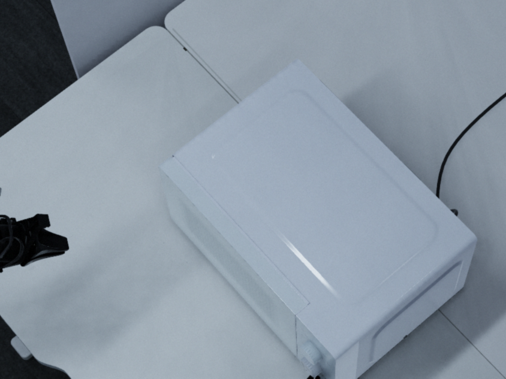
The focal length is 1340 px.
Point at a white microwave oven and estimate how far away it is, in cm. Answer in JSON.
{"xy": [322, 252], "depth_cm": 217.7}
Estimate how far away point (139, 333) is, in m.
2.401
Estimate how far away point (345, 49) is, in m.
2.620
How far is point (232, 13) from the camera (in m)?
2.660
